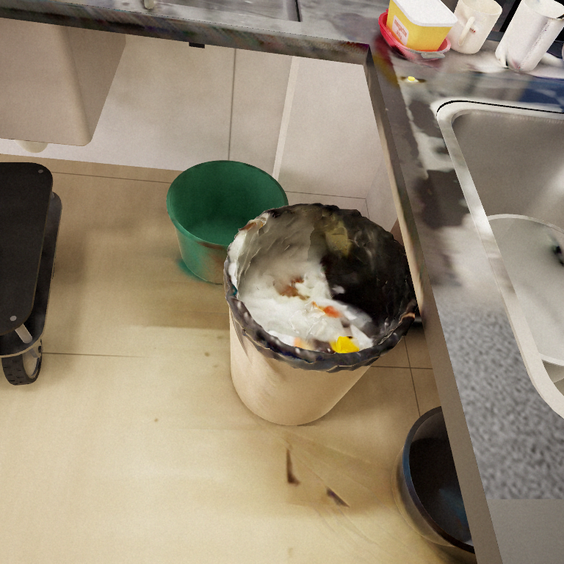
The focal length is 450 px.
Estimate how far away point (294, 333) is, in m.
1.07
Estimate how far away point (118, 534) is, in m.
1.08
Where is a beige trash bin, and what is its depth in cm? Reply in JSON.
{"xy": [334, 274], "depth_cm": 119.3}
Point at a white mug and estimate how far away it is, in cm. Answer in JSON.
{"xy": [530, 16], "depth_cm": 76.3}
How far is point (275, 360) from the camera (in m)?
0.92
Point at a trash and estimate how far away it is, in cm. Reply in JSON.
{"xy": [313, 308], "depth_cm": 110.7}
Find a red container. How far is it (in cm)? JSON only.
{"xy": [445, 46], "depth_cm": 81.2}
